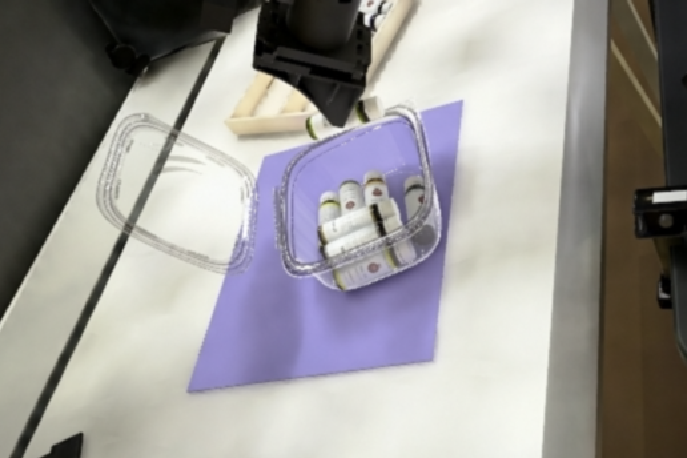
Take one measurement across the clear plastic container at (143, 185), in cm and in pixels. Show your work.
Actual span ≈ 14.8 cm
Opposite edges: (106, 158), (255, 232)
Span in pixels = √((255 - 106)² + (232 - 158)²) = 166 px
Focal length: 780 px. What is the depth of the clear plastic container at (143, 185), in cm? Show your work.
Depth = focal length · actual span / span in pixels = 780 · 14.8 / 166 = 69.5 cm
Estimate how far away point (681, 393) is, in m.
1.30
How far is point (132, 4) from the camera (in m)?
1.18
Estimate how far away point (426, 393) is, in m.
0.62
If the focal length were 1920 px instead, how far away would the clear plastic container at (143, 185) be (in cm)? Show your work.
Depth = focal length · actual span / span in pixels = 1920 · 14.8 / 166 = 171.2 cm
